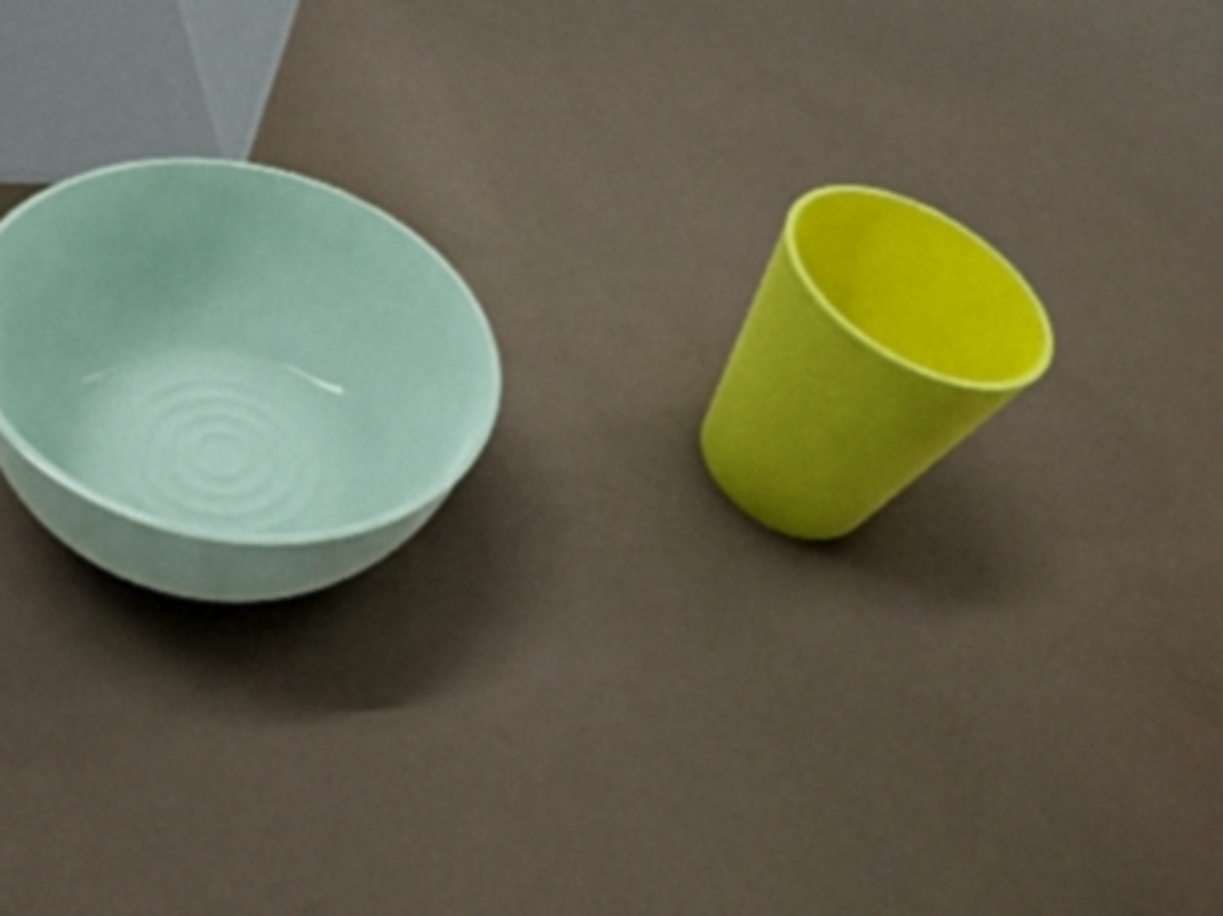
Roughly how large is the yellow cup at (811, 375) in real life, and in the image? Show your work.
Real size ~ 10.1 cm
Edges: (705, 463), (978, 239)
Apparent size = sqrt((978 - 705)**2 + (463 - 239)**2) = 353 px
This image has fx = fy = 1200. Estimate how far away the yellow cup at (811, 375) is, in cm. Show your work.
Depth = focal length * real size / apparent size = 1200 * 10.1 / 353 = 34.3 cm
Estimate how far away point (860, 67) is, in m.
0.58
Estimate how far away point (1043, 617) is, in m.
0.36
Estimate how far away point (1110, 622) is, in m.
0.37
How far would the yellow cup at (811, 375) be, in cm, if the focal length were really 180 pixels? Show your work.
Depth = focal length * real size / apparent size = 180 * 10.1 / 353 = 5.2 cm
